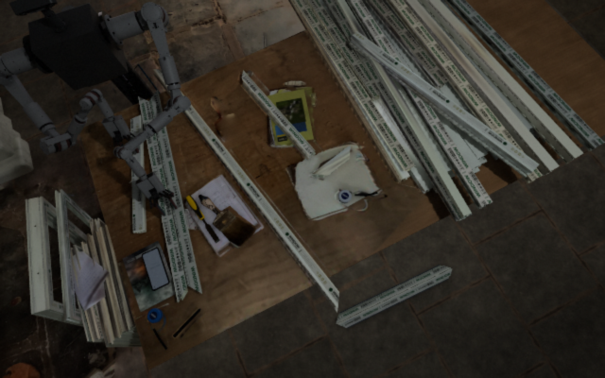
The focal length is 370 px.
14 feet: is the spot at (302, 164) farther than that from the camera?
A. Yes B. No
B. No
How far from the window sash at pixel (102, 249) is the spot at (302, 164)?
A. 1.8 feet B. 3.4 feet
B. 3.4 feet
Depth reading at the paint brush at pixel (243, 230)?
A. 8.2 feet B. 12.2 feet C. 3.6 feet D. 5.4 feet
D. 5.4 feet
